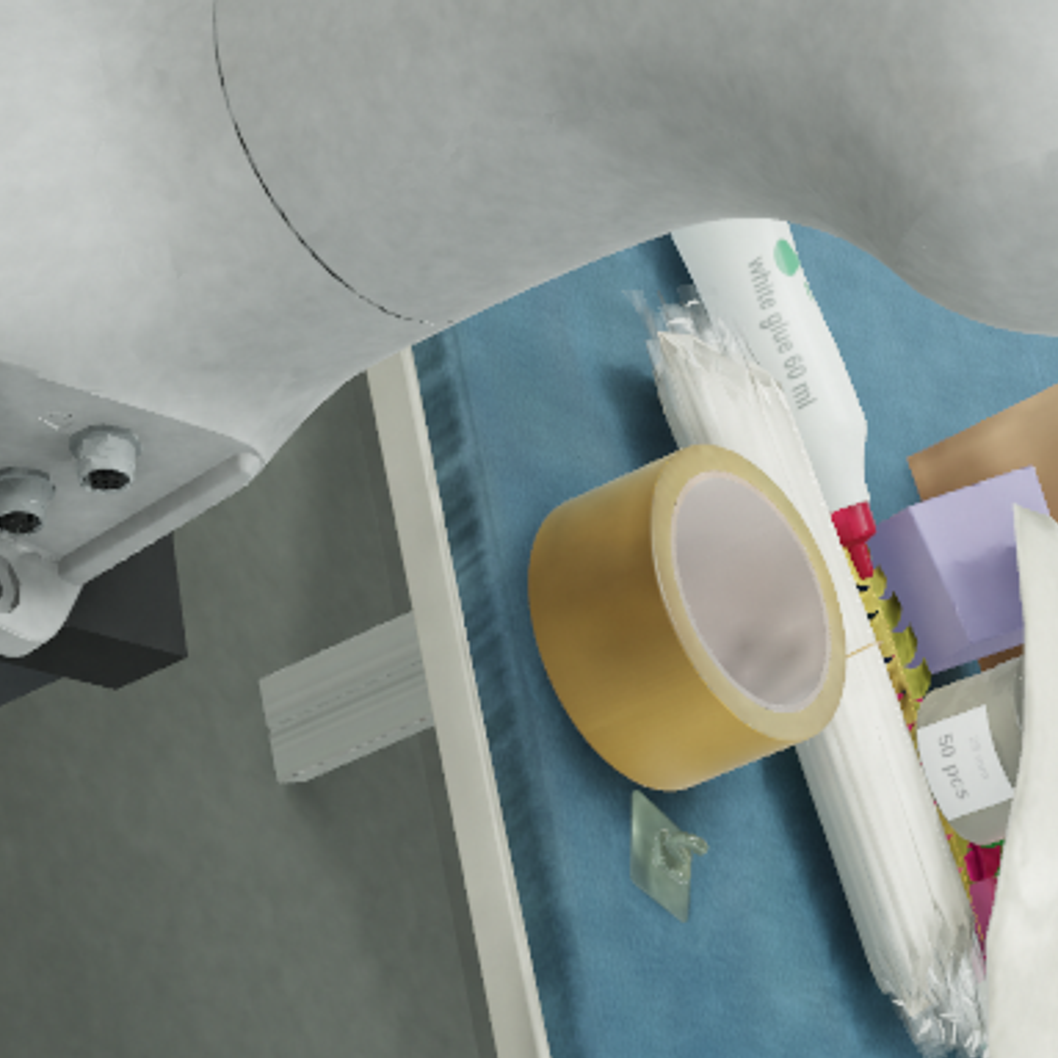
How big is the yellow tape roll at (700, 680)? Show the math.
Real size ~ 9.7 cm
Edges: (627, 472), (746, 764)
Size in pixels = sqrt((746 - 627)**2 + (764 - 472)**2) = 315 px
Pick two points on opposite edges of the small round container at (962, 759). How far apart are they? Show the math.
Real size ~ 5.3 cm
Edges: (949, 685), (978, 844)
Size in pixels = sqrt((978 - 949)**2 + (844 - 685)**2) = 162 px
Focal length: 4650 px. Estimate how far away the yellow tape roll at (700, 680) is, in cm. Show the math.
Depth = focal length * real size / size in pixels = 4650 * 9.7 / 315 = 143.2 cm
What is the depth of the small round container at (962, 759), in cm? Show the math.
Depth = focal length * real size / size in pixels = 4650 * 5.3 / 162 = 152.1 cm
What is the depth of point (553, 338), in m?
1.479
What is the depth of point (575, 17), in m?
1.051
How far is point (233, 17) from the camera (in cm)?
110.6
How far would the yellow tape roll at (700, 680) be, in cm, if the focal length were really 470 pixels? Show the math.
Depth = focal length * real size / size in pixels = 470 * 9.7 / 315 = 14.5 cm
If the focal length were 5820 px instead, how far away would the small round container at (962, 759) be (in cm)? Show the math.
Depth = focal length * real size / size in pixels = 5820 * 5.3 / 162 = 190.4 cm
